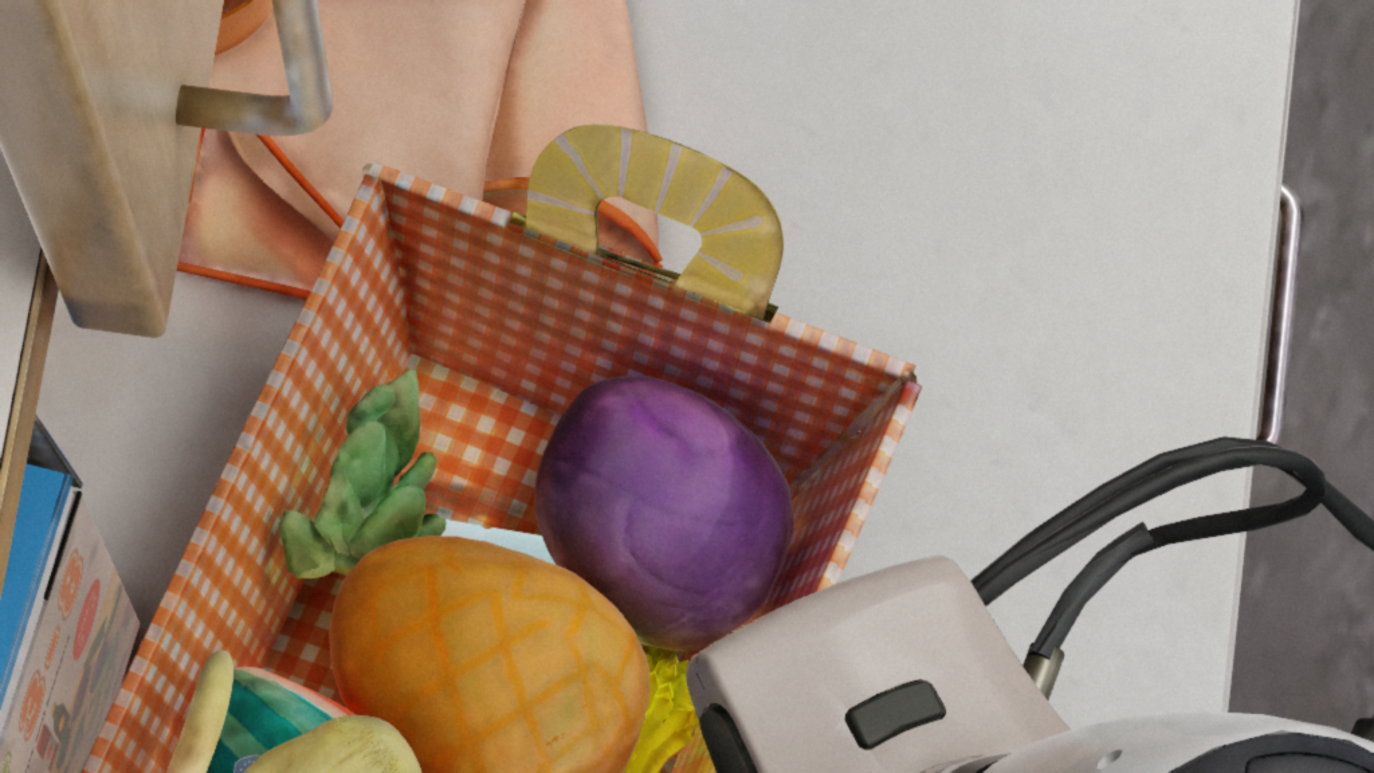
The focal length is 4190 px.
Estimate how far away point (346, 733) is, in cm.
118.9
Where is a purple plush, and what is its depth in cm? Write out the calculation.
Position in the image: (651, 529)
Edges: (563, 413), (764, 601)
Apparent size = sqrt((764 - 563)^2 + (601 - 413)^2) = 275 px
Actual size: about 8.5 cm
Distance from the camera = focal length * actual size / apparent size = 4190 * 8.5 / 275 = 129.5 cm
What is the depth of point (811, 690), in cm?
88.0
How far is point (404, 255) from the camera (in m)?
1.307
